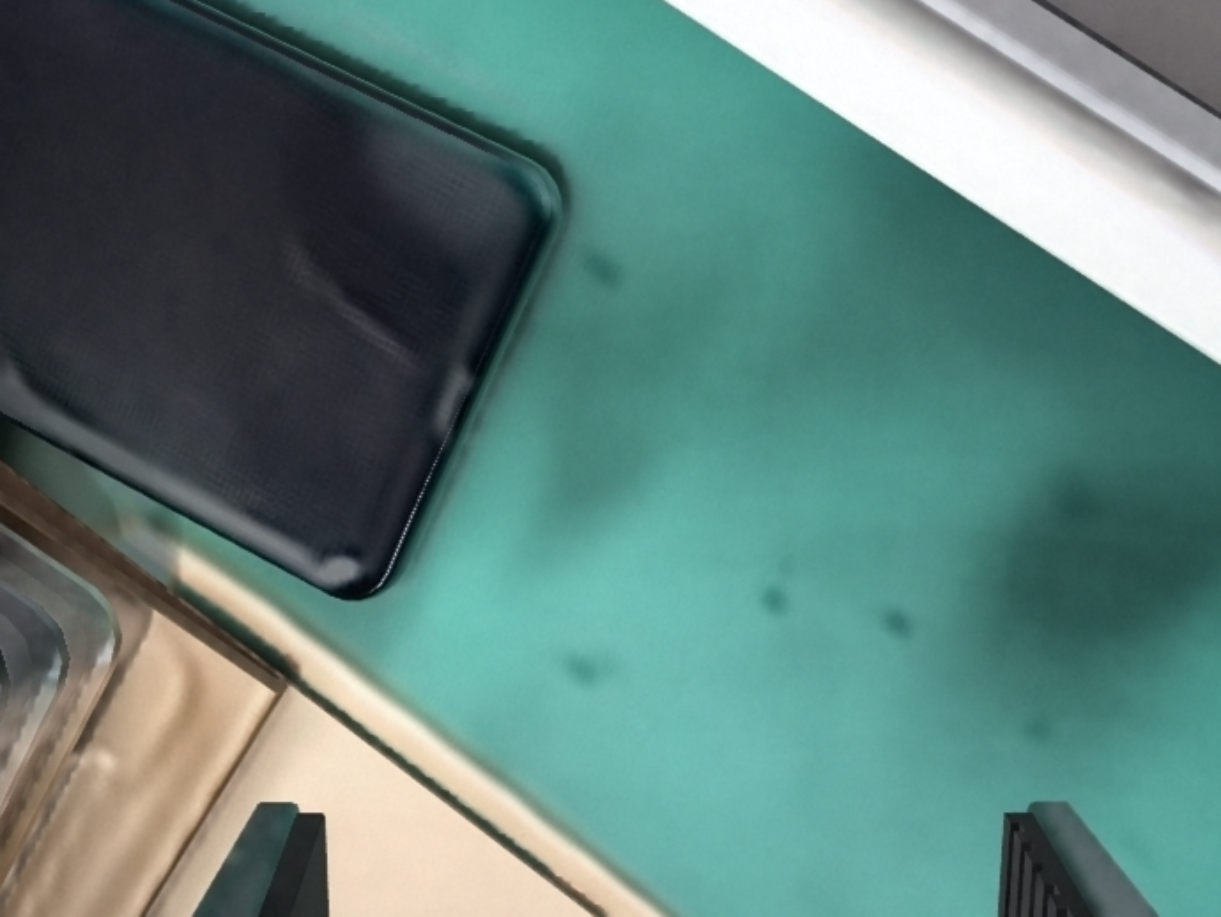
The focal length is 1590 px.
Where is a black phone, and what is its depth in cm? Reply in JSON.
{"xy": [280, 245], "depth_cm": 25.4}
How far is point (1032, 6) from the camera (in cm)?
23.0
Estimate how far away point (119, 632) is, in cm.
25.3
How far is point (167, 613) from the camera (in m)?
0.26
